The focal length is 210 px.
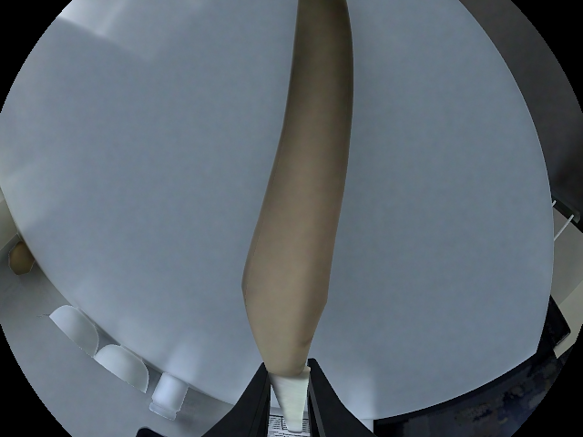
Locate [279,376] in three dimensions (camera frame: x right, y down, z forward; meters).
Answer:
(-0.005, 0.064, 0.070)

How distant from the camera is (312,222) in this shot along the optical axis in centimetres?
3.9

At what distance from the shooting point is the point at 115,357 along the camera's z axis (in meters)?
0.22

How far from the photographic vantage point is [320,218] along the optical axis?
39mm

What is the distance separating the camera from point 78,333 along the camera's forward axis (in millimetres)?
191

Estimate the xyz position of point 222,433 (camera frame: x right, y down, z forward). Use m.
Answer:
(-0.018, 0.058, 0.034)

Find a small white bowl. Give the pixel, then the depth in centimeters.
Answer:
(133, 373), 22.0 centimeters

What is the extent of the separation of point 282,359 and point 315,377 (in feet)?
0.06

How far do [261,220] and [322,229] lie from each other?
12 millimetres

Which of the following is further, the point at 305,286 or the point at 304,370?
the point at 304,370

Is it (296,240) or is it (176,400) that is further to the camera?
(176,400)

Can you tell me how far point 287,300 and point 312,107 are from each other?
4.0 cm

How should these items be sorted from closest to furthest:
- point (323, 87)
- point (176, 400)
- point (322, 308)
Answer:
point (323, 87)
point (322, 308)
point (176, 400)

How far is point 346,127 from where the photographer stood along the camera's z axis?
1.33 inches

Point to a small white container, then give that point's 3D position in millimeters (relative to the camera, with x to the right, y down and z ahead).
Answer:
(168,396), at (-220, 319, 242)

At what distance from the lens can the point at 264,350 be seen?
2.30 inches

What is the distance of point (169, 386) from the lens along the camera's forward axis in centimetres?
25.9

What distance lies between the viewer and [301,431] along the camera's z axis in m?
0.11

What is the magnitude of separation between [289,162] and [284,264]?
2.0cm
